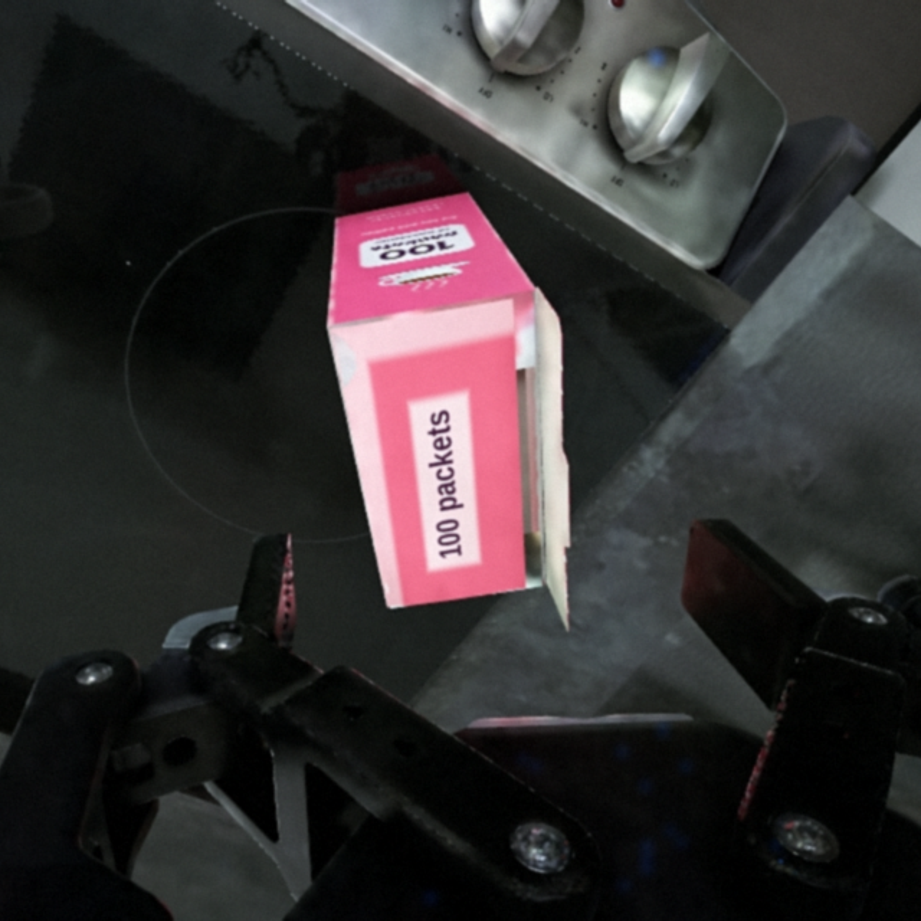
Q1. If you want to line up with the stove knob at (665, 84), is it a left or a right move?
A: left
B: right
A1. B

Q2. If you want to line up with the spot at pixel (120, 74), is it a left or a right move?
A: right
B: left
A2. B

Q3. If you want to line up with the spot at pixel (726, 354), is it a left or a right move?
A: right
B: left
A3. A

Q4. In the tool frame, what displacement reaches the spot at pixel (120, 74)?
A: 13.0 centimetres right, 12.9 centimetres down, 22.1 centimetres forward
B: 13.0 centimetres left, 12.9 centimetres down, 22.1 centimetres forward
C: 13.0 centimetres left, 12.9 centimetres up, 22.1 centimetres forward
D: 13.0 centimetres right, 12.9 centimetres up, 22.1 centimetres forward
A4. C

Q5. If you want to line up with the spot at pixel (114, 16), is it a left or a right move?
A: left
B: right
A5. A

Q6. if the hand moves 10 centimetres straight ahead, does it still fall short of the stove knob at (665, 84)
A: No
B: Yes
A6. B

